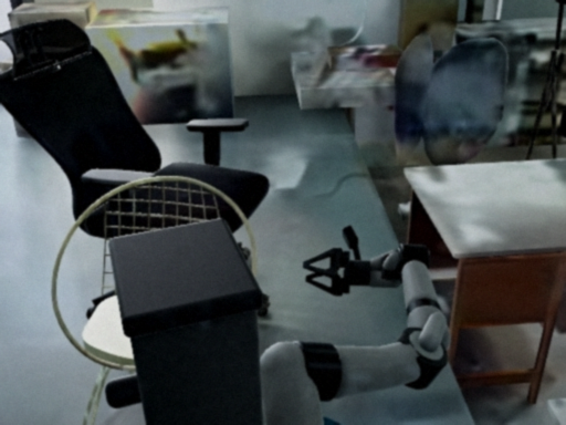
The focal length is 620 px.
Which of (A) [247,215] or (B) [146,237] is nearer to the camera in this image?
(B) [146,237]

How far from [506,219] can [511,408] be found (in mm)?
743

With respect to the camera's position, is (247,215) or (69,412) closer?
(69,412)

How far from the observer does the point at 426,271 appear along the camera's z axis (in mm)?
1241

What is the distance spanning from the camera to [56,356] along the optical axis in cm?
223.2

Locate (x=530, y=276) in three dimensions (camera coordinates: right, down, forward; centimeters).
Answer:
(83.4, 21.5, 210.9)

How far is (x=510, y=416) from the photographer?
7.751 ft

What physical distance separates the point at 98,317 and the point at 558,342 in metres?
1.997

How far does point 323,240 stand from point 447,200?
0.680 m

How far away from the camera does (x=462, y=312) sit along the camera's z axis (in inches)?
85.07

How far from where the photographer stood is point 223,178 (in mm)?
2378

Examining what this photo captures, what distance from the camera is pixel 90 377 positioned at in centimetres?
213.7

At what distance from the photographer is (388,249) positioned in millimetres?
2797

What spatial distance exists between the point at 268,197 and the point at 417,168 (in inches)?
35.36

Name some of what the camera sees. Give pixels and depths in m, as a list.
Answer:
- yellow wire chair [103,327]: 1.671 m

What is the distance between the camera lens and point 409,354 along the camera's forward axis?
1.016 m

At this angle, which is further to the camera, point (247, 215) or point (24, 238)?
point (24, 238)

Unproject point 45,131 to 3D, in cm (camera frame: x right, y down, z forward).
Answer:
(-83.5, -28.6, 219.9)
